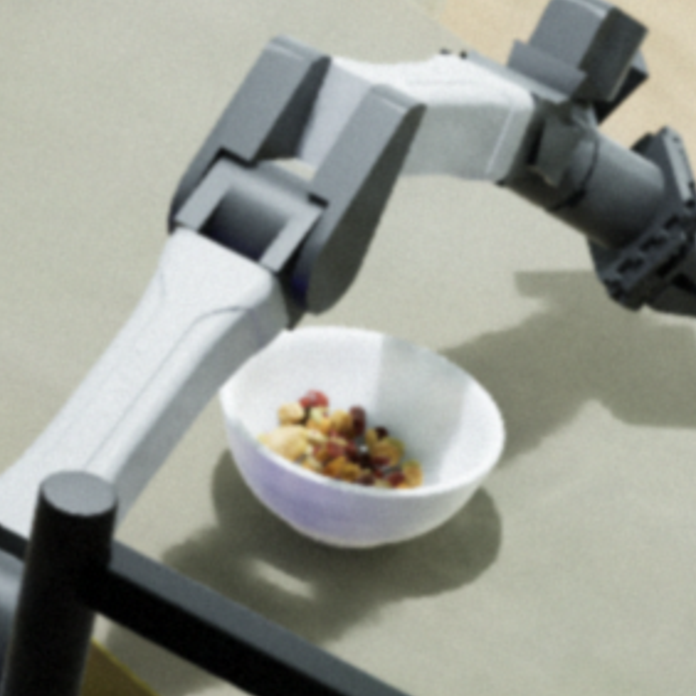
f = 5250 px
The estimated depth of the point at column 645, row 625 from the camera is 2.98 metres.
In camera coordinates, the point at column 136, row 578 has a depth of 2.07 metres.
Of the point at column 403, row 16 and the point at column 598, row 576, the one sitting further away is the point at column 403, row 16.
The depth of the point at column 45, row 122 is 3.32 metres.
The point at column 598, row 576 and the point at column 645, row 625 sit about 0.05 metres from each other.
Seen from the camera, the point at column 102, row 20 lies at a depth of 3.43 metres.
